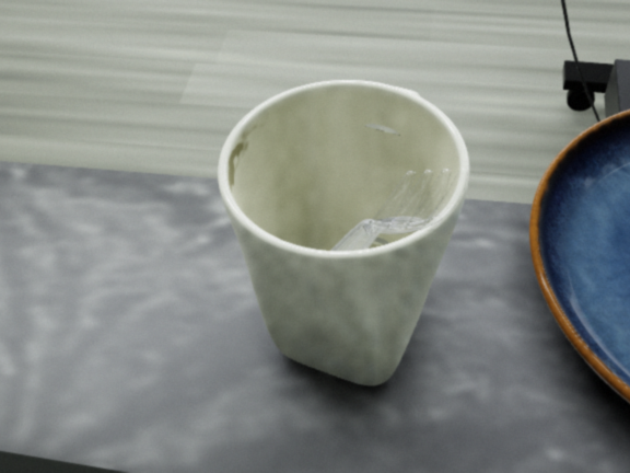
The depth of the clear plastic fork at (430, 220) is 0.23 meters.
Given the point at (556, 18) and the point at (526, 153), the farther one from the lens is the point at (556, 18).
Relative to the camera, the point at (86, 119) sits at a depth of 1.78 meters.
The point at (504, 220) is at a depth of 0.39 meters.
In this image, the depth of the point at (377, 205) is roughly 0.34 meters.
Taking depth into account, the point at (86, 119) and the clear plastic fork at (430, 220) are 1.67 meters apart.
The depth of the point at (528, 195) exceeds that of the point at (58, 307) by 1.17 meters.
A straight line from the point at (556, 18) to the point at (504, 220) would be 1.72 meters long.
